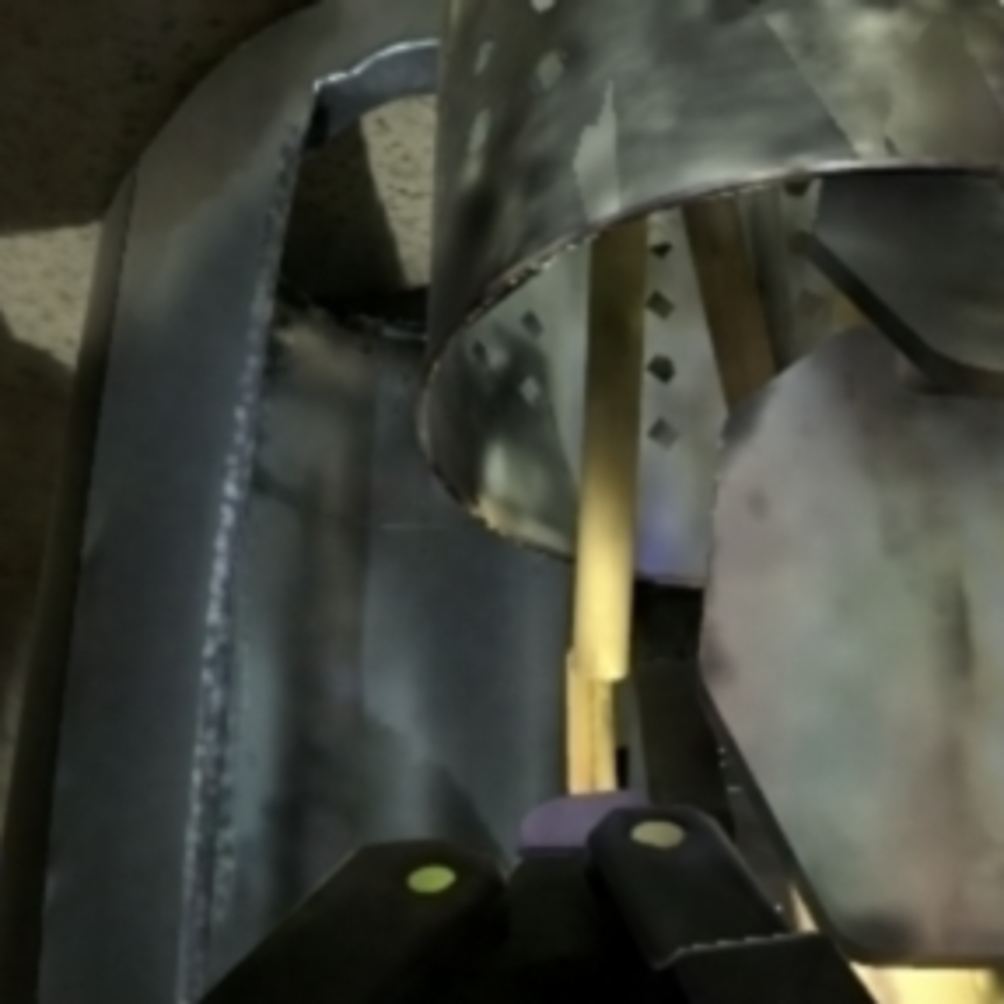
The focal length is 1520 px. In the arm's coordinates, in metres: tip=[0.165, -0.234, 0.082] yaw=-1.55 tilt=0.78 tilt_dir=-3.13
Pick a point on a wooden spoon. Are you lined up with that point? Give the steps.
Wooden spoon: at (617, 306)
Going straight down, the gripper lands at: (800, 83)
Offset right in the image ≈ -0.024 m
Offset up in the image ≈ -0.053 m
Image right, in the arm's axes = (cos(yaw), sin(yaw)) = (cos(-1.55), sin(-1.55)) = (0.021, -1.000)
Image up, in the arm's axes = (-sin(yaw), cos(yaw)) = (1.000, 0.021)
Move = offset right × image right + offset up × image up = -0.024 × (0.021, -1.000) + (-0.053) × (1.000, 0.021) = (-0.054, 0.023) m
Goal = tip + move = (0.165, -0.234) + (-0.054, 0.023) = (0.111, -0.211) m
Length of the move = √((-0.054)² + 0.023²) = 0.059 m
Lined up (within 0.02 m)? 0.059 ≥ 0.02, so no
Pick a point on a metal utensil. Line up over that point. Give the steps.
Metal utensil: at (781, 306)
Going straight down, the gripper lands at: (800, 83)
Offset right in the image ≈ 0.005 m
Offset up in the image ≈ -0.059 m
Image right, in the arm's axes = (cos(yaw), sin(yaw)) = (cos(-1.55), sin(-1.55)) = (0.021, -1.000)
Image up, in the arm's axes = (-sin(yaw), cos(yaw)) = (1.000, 0.021)
Move = offset right × image right + offset up × image up = 0.005 × (0.021, -1.000) + (-0.059) × (1.000, 0.021) = (-0.059, -0.006) m
Goal = tip + move = (0.165, -0.234) + (-0.059, -0.006) = (0.106, -0.240) m
Length of the move = √((-0.059)² + (-0.006)²) = 0.059 m
Lined up before the move (within 0.02 m)? 0.059 ≥ 0.02, so no
